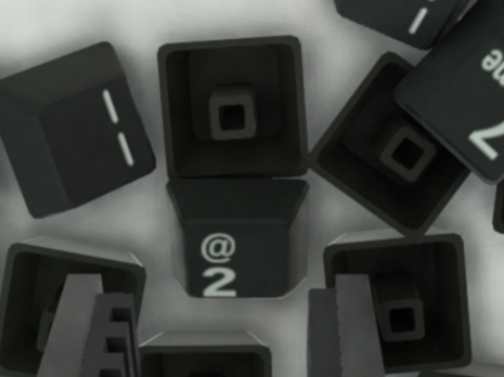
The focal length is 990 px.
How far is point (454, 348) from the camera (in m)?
0.13
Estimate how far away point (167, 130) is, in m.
0.13
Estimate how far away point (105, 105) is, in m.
0.12
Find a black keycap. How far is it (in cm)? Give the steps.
Pixel: (257, 220)
Endpoints: (169, 238), (308, 238)
Size in pixels = 308 - 169 = 139 px
True size: about 1.8 cm
Distance from the camera = focal length * true size / size in pixels = 990 * 1.8 / 139 = 12.8 cm
